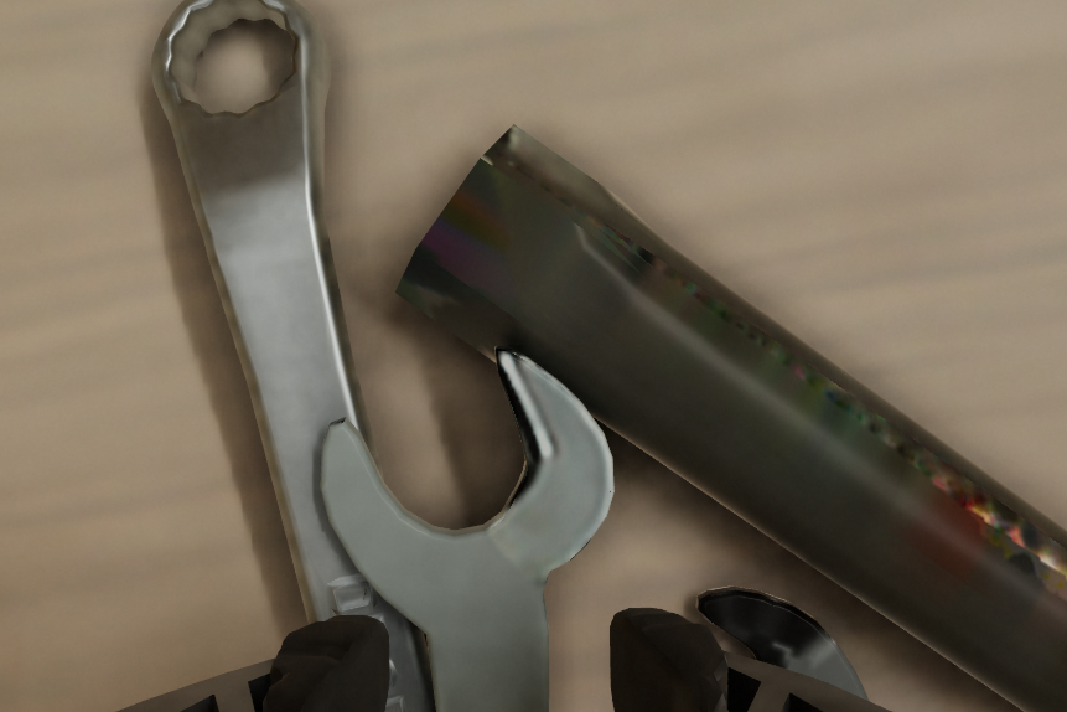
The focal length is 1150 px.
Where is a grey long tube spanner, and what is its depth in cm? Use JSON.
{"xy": [931, 534], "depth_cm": 13.1}
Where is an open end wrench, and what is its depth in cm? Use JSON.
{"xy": [559, 493], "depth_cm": 13.5}
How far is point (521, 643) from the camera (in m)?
0.135
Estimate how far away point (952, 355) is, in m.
0.153
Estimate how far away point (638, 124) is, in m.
0.153
